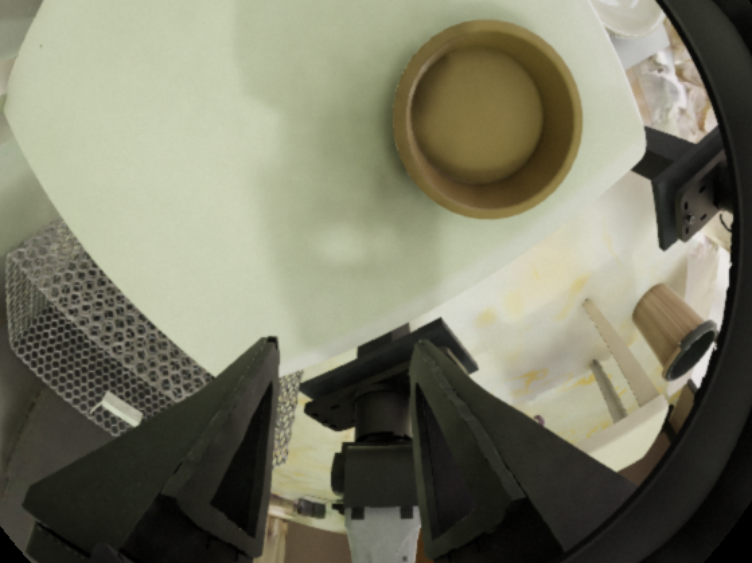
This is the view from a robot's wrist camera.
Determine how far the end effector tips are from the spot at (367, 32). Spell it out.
one hundred fifty millimetres

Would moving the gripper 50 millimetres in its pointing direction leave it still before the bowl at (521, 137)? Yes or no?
yes

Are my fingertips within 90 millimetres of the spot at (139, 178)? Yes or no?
no

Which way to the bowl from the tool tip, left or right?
right

